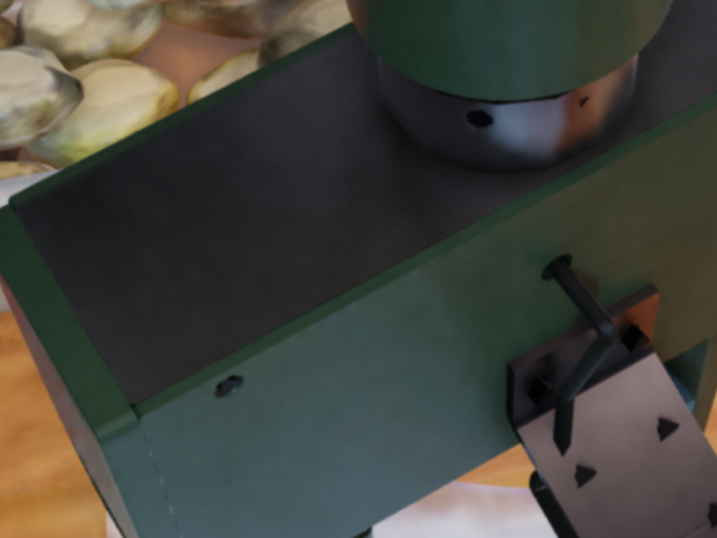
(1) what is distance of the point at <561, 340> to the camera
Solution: approx. 0.267m
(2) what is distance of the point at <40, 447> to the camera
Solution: approx. 0.531m
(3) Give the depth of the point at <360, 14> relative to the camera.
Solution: approx. 0.221m
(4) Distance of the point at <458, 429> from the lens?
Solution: approx. 0.274m
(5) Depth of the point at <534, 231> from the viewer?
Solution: approx. 0.239m
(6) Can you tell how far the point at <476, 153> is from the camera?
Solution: approx. 0.234m
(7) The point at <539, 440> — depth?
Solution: approx. 0.279m
